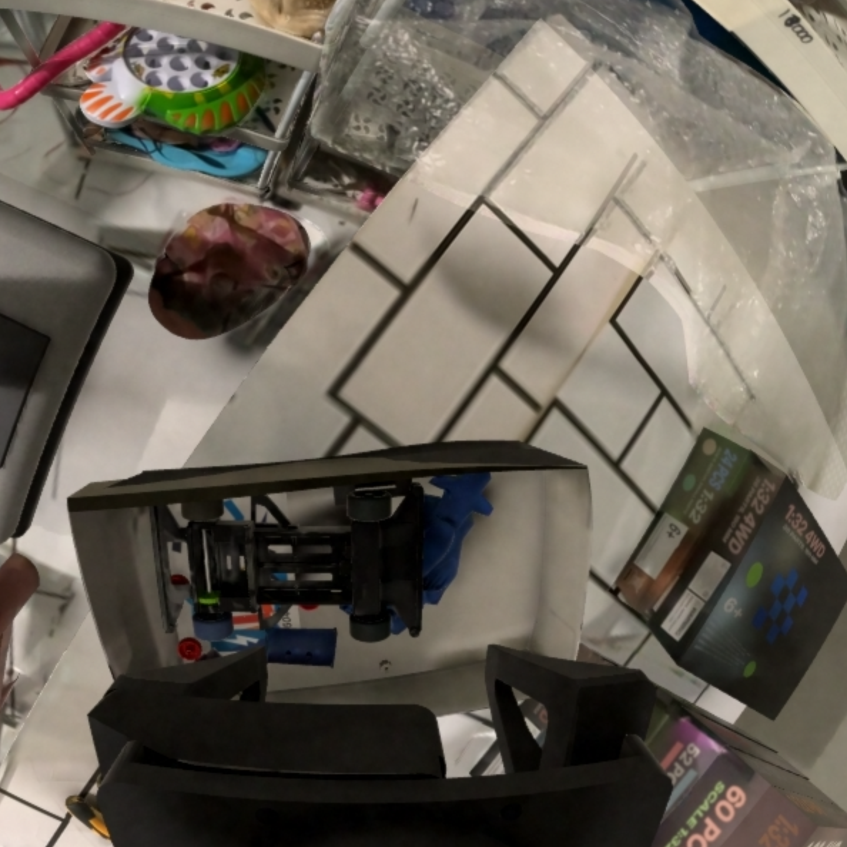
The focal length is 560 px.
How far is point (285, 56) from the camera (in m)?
0.36
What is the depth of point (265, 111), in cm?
59.0
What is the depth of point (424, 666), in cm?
32.2
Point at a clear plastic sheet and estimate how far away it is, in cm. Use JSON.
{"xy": [452, 87], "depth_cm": 24.9}
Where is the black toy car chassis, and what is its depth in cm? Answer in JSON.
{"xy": [385, 552], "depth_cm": 27.8}
